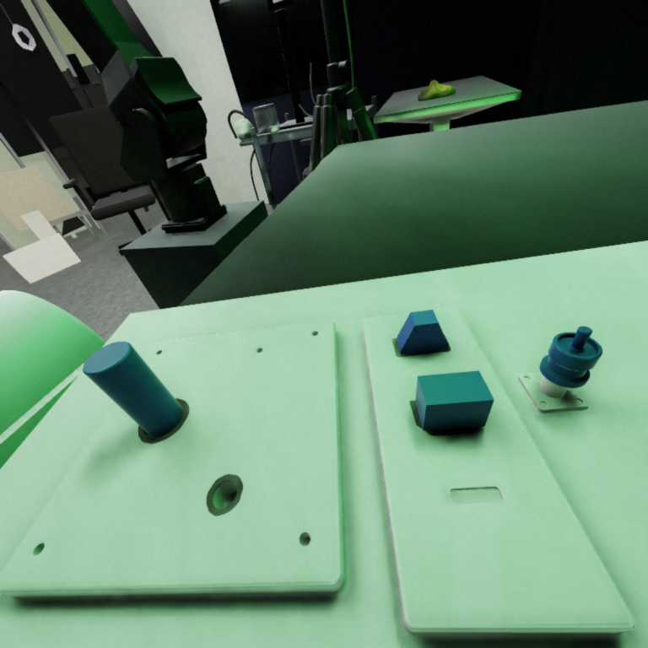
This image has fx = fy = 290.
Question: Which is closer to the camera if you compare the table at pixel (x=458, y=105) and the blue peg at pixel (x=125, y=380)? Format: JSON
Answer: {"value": "blue peg"}

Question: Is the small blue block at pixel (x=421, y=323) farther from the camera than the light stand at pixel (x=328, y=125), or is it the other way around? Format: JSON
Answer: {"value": "light stand"}

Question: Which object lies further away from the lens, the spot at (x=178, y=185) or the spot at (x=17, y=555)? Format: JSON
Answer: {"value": "spot at (x=178, y=185)"}

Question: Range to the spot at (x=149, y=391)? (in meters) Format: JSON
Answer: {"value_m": 0.111}

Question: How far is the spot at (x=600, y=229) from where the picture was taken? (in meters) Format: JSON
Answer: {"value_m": 0.211}

